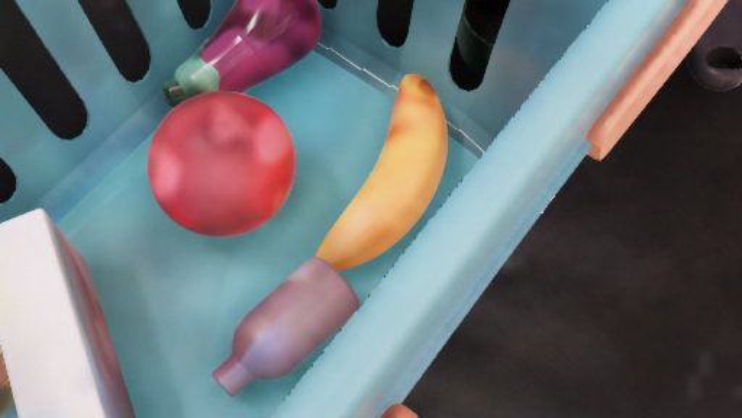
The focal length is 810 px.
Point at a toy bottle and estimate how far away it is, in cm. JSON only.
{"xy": [268, 343], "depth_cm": 22.4}
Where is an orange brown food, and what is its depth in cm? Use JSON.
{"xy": [392, 203], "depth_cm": 24.5}
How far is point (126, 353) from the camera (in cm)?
24.6
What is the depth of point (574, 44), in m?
0.137
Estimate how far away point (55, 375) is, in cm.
20.4
